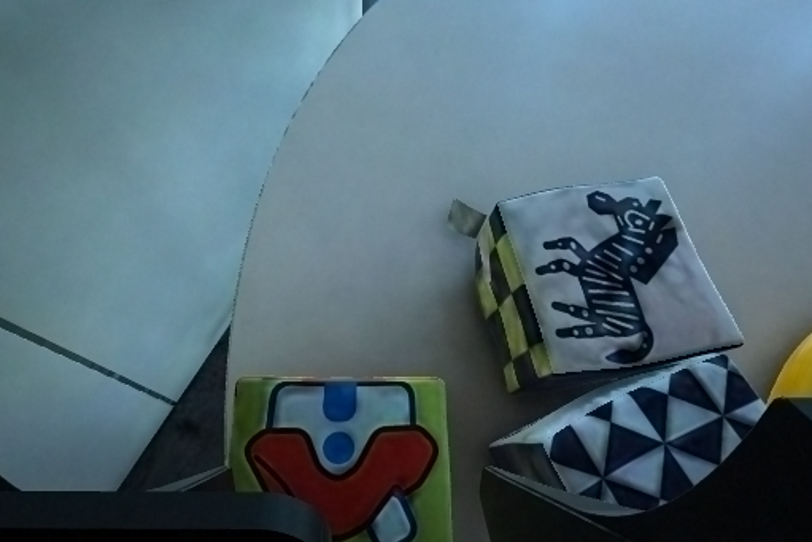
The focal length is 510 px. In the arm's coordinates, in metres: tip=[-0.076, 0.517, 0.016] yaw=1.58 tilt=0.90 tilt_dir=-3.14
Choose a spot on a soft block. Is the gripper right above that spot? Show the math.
Soft block: pixel (568, 312)
Going straight down, the gripper lands at: (357, 480)
Offset right in the image ≈ 0.084 m
Offset up in the image ≈ 0.061 m
Image right, in the arm's axes = (cos(yaw), sin(yaw)) = (cos(1.58), sin(1.58)) = (-0.009, 1.000)
Image up, in the arm's axes = (-sin(yaw), cos(yaw)) = (-1.000, -0.009)
Move = offset right · image right + offset up · image up = 0.084 · (-0.009, 1.000) + 0.061 · (-1.000, -0.009) = (-0.062, 0.083) m
Goal = tip + move = (-0.076, 0.517) + (-0.062, 0.083) = (-0.138, 0.600) m
Length of the move = √((-0.062)² + 0.083²) = 0.104 m
Lined up (within 0.02 m)? 0.104 ≥ 0.02, so no
